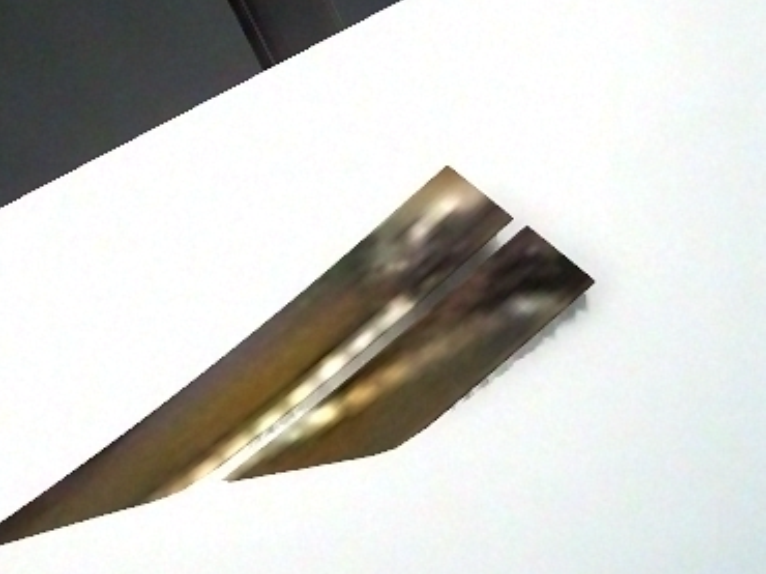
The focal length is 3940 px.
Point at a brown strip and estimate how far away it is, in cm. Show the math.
Pixel: (330, 342)
Endpoints: (67, 526), (486, 195)
Span in the image = sqrt((486 - 67)^2 + (526 - 195)^2) = 534 px
Actual span ≈ 6.6 cm
Distance = focal length * actual span / span in the image = 3940 * 6.6 / 534 = 48.7 cm
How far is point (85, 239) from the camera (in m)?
0.522
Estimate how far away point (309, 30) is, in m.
1.219
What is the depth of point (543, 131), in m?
0.500
